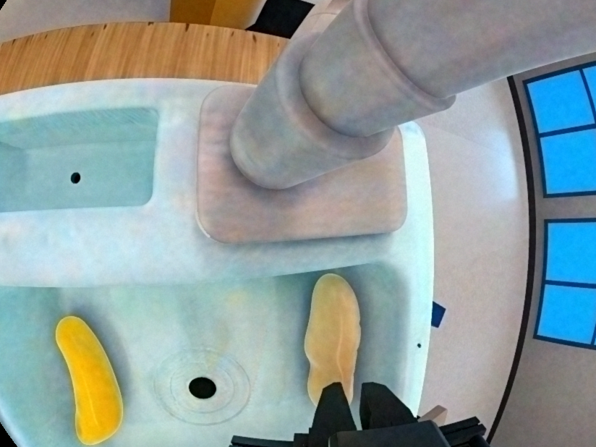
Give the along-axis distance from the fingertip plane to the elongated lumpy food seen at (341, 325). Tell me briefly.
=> That'd be 24 mm.
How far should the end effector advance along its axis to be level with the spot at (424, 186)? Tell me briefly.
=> 17 mm in the pointing direction.
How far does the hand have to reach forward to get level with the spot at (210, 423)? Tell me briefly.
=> The spot at (210, 423) is 16 mm ahead.
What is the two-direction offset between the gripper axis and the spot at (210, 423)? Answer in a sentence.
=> It's 87 mm left and 45 mm down in the gripper's frame.
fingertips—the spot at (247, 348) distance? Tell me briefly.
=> 67 mm from the fingertips.
